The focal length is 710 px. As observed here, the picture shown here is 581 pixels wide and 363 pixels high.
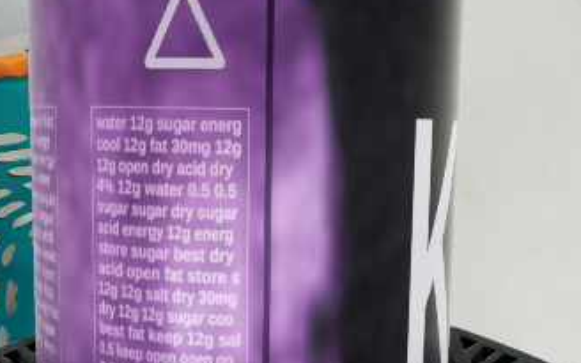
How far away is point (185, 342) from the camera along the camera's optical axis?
7.3 centimetres

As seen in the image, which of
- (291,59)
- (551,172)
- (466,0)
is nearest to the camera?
(291,59)

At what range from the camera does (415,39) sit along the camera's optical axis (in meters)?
0.077

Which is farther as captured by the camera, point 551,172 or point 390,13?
point 551,172

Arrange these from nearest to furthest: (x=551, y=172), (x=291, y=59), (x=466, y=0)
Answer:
(x=291, y=59) → (x=551, y=172) → (x=466, y=0)

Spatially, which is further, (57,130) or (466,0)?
(466,0)

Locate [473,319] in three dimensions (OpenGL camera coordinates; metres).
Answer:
(0.082, -0.062, -0.315)

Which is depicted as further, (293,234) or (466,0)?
(466,0)

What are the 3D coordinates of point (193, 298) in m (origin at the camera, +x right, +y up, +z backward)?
(-0.010, -0.012, -0.072)

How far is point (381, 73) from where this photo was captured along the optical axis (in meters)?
0.075

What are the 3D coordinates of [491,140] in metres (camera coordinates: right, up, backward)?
(0.096, 0.019, -0.341)

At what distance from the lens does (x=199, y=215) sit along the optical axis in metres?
0.072

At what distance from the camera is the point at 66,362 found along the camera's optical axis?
3.16 inches

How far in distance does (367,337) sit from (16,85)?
29.0cm

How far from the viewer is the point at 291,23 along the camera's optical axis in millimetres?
70

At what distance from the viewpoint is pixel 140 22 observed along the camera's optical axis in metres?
0.071

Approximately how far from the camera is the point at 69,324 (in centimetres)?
7.9

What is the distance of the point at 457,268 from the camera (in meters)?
0.323

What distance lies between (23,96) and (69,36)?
0.918 ft

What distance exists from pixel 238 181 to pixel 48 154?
2.4cm

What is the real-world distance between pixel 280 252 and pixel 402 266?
0.050ft

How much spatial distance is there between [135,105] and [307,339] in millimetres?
30
